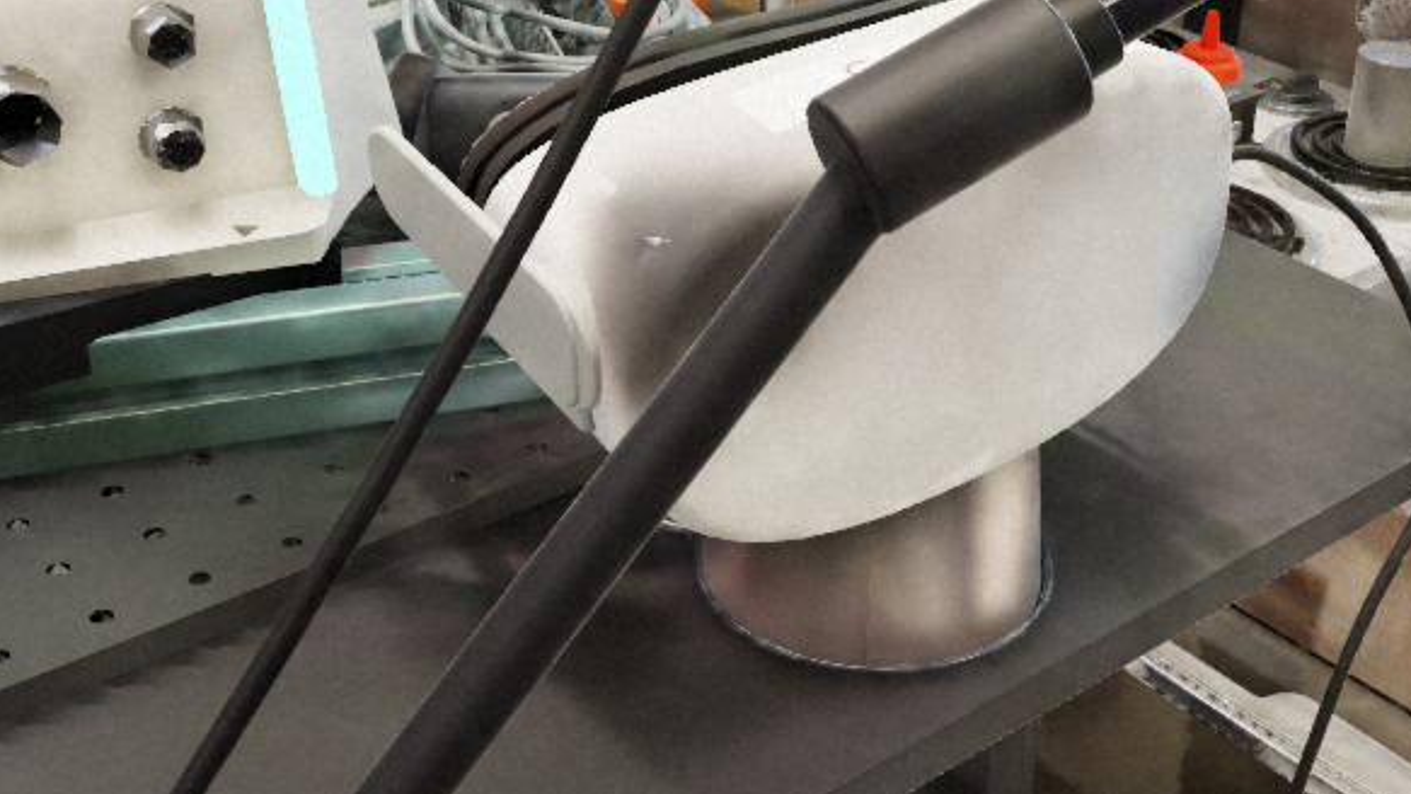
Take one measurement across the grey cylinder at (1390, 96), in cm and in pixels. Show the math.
Physical size ~ 7.3 cm
Edge pixels: (1379, 166), (1400, 41)
Size in pixels = sqrt((1400 - 1379)**2 + (166 - 41)**2) = 127 px
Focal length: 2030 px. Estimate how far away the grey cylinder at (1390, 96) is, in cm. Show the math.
Depth = focal length * physical size / size in pixels = 2030 * 7.3 / 127 = 116.7 cm
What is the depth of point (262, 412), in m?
0.563
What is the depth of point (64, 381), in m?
0.535
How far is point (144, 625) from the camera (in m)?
0.492
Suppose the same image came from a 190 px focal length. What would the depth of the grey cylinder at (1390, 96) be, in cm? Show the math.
Depth = focal length * physical size / size in pixels = 190 * 7.3 / 127 = 10.9 cm
